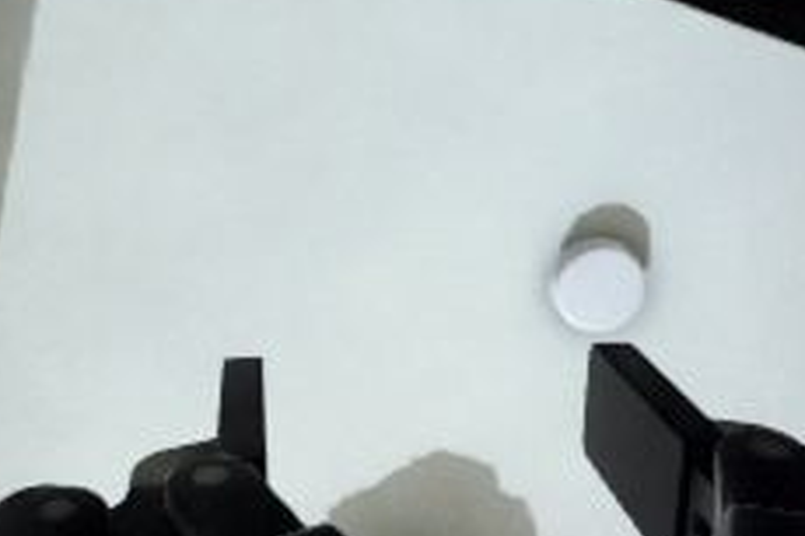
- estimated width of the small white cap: 30 mm
